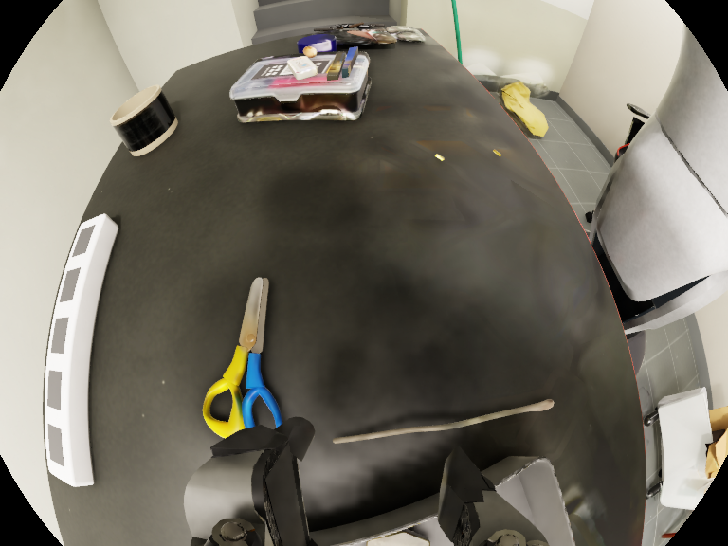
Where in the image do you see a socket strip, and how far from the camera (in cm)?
(103, 231), 20.7 cm

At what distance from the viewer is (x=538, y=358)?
0.558 ft

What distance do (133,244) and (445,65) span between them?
520 millimetres

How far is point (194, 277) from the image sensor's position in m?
0.205

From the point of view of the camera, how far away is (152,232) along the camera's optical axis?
0.750 feet

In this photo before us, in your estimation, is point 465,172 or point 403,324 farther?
point 465,172

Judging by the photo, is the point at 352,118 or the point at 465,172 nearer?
the point at 465,172

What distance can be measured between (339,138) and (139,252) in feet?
0.789

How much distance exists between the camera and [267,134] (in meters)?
0.284

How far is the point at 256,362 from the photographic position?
16.8 centimetres

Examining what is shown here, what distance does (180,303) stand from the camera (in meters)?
0.195

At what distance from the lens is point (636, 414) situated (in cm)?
13.8

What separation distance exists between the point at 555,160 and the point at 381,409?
1903 mm

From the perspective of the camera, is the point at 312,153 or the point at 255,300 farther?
the point at 312,153

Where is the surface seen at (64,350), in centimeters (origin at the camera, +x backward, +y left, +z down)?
(-14.2, 27.2, 7.0)

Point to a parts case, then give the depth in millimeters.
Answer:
[267,90], 256 millimeters

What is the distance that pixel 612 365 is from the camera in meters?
0.161

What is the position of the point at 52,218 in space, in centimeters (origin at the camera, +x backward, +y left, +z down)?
(-69.2, 143.8, -25.2)

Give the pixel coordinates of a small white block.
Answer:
(300, 65)

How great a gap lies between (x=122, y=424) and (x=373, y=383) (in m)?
0.216
